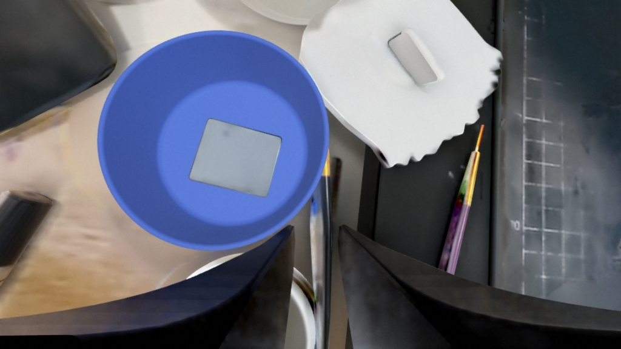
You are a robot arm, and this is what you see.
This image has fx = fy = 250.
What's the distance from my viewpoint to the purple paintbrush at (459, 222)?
10.4 cm

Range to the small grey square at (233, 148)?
11.7 cm

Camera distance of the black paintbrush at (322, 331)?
10.9 cm

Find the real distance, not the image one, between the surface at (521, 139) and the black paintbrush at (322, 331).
12.5 cm

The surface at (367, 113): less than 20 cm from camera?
yes

